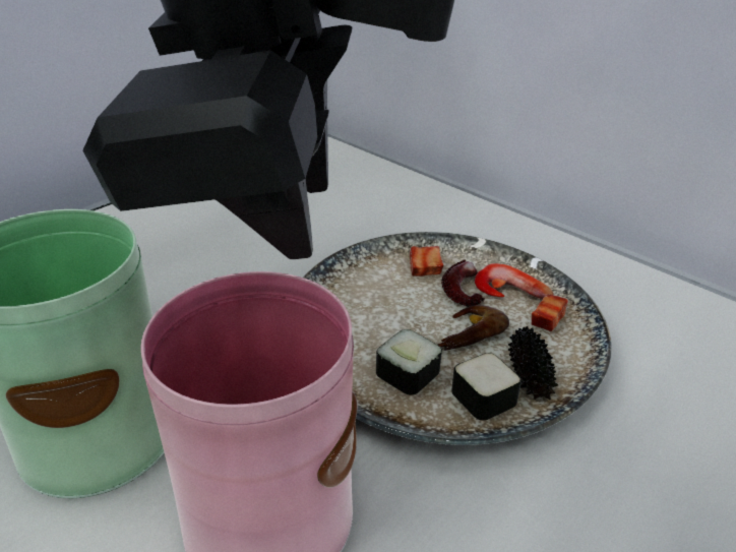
- Give the 3D distance separating the green cup at (50, 273) and the spot at pixel (21, 524).
- 6.3 inches.
- What depth would a depth sensor at the camera report for the green cup at (50, 273)?
- 17.2 inches.
- distance camera the black spiky food at (529, 363)
- 19.2 inches.
- What's the depth to the orange shrimp at (526, 283)?
- 23.1 inches.
- Of the pink cup at (265, 353) and the spot at pixel (333, 477), is the latter farther from the camera? (Y/N)
- N.
- Which one is farther, camera-wise: the dark red curved food at (465, 270) or the spot at pixel (336, 39)?
- The dark red curved food at (465, 270).
